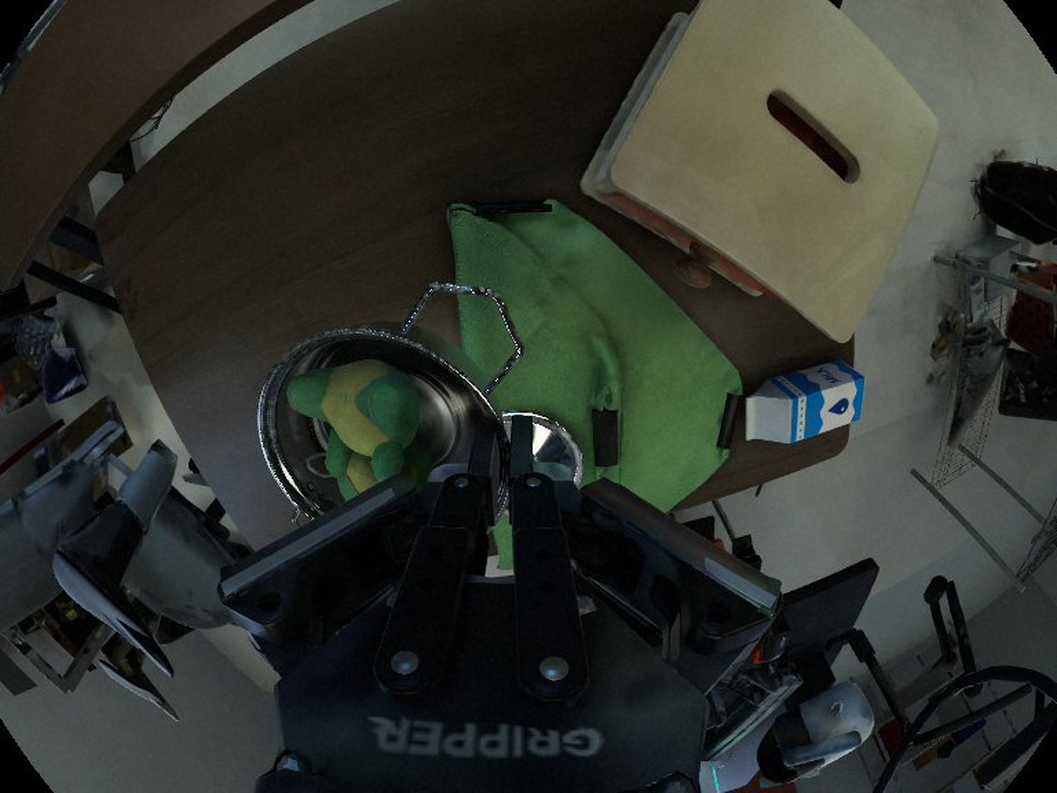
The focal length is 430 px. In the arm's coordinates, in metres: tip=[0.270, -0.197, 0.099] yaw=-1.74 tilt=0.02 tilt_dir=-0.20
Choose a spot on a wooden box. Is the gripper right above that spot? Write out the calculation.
Wooden box: pixel (658, 167)
Spot straight below the gripper: (515, 334)
Offset right in the image ≈ 0.060 m
Offset up in the image ≈ 0.102 m
Image right, in the arm's axes = (cos(yaw), sin(yaw)) = (cos(-1.74), sin(-1.74)) = (-0.168, -0.986)
Image up, in the arm's axes = (-sin(yaw), cos(yaw)) = (0.986, -0.168)
Move = offset right · image right + offset up · image up = 0.060 · (-0.168, -0.986) + 0.102 · (0.986, -0.168) = (0.090, -0.076) m
Target = tip + move = (0.270, -0.197) + (0.090, -0.076) = (0.360, -0.273) m
Distance to move = √(0.090² + (-0.076)²) = 0.118 m
Lined up (within 0.02 m)? 0.118 ≥ 0.02, so no
